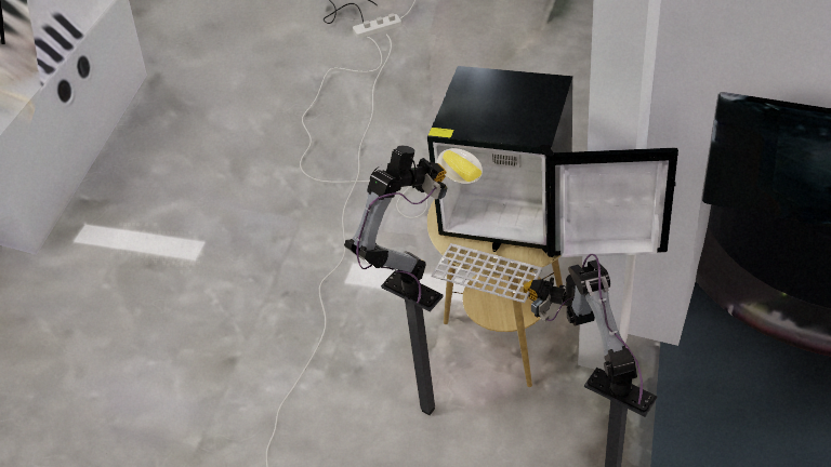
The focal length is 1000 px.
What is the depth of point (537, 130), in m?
3.282
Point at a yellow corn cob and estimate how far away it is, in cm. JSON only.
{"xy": [462, 168], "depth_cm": 317.0}
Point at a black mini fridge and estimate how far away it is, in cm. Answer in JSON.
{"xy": [512, 205], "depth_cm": 365.4}
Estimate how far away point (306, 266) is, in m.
4.596
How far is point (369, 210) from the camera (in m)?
3.042
